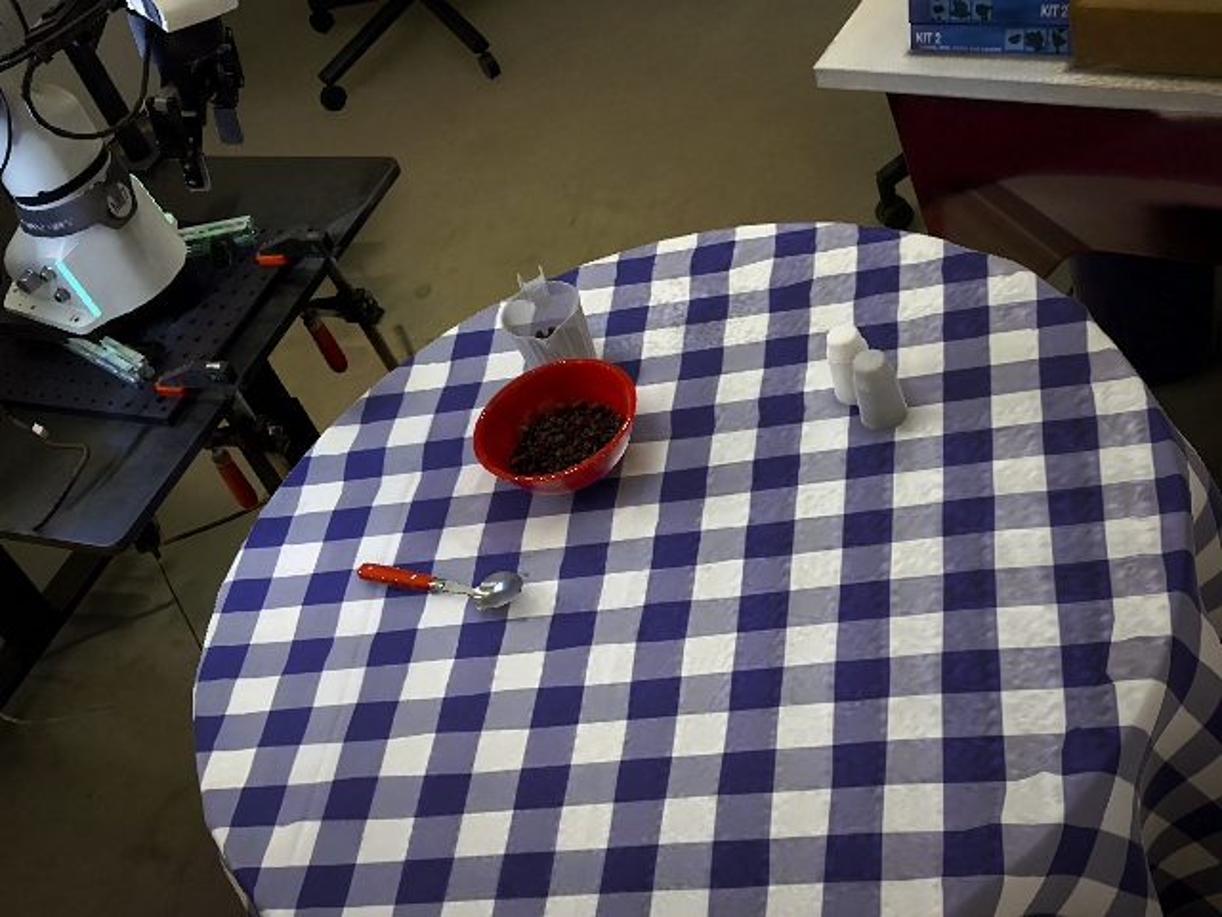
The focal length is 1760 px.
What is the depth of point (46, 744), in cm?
273.4
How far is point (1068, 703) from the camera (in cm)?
133.8
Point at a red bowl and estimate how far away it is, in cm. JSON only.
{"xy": [610, 390], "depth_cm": 170.7}
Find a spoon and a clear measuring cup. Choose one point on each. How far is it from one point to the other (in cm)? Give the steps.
Spoon: pixel (503, 581), depth ~ 160.0 cm
Clear measuring cup: pixel (554, 306), depth ~ 178.4 cm
Offset across the image ~ 26.9 cm
Depth offset = 178.4 - 160.0 = 18.4 cm
Total distance = sqrt(offset across the image**2 + depth offset**2) = sqrt(26.9**2 + 18.4**2) = 32.6 cm
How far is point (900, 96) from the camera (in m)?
2.01
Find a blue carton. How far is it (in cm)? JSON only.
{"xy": [1018, 44], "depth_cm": 193.4}
